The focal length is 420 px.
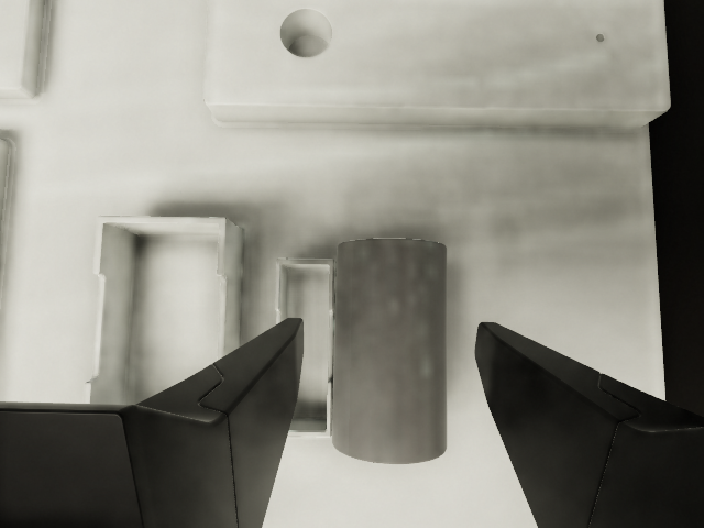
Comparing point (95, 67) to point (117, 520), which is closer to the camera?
point (117, 520)

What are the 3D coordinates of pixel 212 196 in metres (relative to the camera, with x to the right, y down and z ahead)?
(-0.048, -0.023, 0.144)

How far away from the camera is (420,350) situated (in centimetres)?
10.8

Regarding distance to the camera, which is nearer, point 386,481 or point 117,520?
point 117,520

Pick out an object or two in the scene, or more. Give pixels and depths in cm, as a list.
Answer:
- thick gray cylinder (391, 410): 10.5 cm

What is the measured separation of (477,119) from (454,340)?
75mm

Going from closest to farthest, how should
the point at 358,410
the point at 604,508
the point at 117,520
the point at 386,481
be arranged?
the point at 117,520, the point at 604,508, the point at 358,410, the point at 386,481

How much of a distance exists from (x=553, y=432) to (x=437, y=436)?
0.04m

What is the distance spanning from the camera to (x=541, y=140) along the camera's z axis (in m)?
0.15

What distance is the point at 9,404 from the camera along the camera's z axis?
0.124 feet

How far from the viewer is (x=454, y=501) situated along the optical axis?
5.29 inches

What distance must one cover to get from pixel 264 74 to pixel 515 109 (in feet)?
0.27

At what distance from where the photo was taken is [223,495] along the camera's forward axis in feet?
0.20

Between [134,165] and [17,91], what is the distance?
0.04m

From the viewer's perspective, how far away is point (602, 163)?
0.15m

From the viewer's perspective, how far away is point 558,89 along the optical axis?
0.14 m

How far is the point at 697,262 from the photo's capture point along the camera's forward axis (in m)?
0.15

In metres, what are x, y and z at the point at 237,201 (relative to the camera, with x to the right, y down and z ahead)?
(-0.040, -0.021, 0.144)
